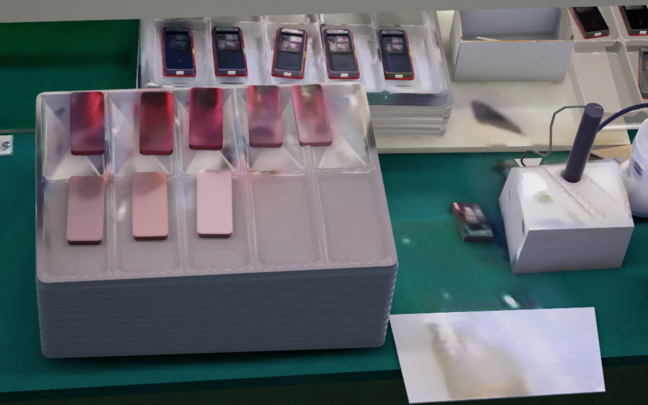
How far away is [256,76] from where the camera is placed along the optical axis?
2.530 metres

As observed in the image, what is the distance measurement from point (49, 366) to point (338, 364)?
408mm

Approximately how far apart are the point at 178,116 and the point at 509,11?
0.664 metres

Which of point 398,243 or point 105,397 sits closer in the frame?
point 398,243

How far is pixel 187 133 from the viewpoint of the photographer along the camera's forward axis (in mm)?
2314

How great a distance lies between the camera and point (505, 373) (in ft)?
7.502

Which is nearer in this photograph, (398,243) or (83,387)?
(83,387)

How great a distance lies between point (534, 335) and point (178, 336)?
52.2cm

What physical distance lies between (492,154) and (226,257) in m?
0.588

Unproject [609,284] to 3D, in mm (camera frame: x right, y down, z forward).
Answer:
(433, 124, 2412)

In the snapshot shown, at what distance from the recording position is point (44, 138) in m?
2.283

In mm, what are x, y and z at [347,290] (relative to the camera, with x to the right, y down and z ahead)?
(32, 121, 2199)

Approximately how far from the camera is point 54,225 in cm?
218.5

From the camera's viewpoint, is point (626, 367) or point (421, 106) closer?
point (421, 106)

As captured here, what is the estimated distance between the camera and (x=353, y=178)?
228.1 cm

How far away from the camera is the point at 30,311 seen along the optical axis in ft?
7.548

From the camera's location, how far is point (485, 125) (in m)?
2.590
